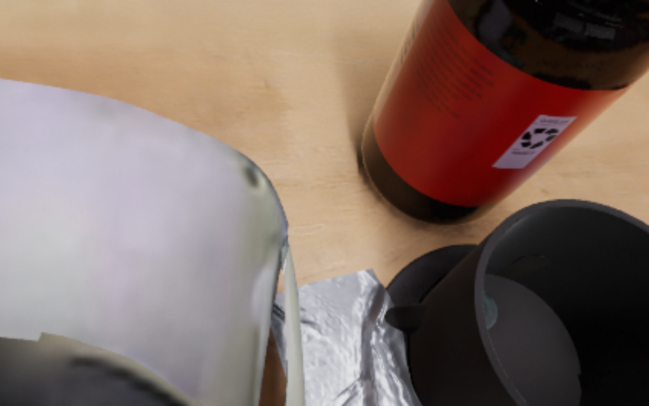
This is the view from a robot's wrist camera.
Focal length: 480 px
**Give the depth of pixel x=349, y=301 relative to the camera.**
Looking through the camera, pixel x=349, y=301 is about 194 mm away.

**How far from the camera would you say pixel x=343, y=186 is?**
From where the picture was taken, pixel x=343, y=186 is about 219 mm away.

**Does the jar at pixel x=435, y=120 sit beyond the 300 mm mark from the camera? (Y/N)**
N

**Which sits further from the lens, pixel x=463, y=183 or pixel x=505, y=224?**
Comparing how far pixel x=505, y=224 and pixel x=463, y=183 are from the camera, the farther is pixel x=463, y=183.

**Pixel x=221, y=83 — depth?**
Seen from the camera, pixel x=221, y=83 lies at a depth of 232 mm.

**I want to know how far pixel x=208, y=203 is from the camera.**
The camera sees pixel x=208, y=203 at a depth of 124 mm.

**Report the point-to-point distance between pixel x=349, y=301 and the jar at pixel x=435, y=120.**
The Euclidean distance from pixel x=349, y=301 to the jar at pixel x=435, y=120 measures 79 mm.

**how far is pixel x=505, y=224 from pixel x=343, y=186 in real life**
A string stretched from pixel x=343, y=186 to pixel x=505, y=224 would measure 88 mm.

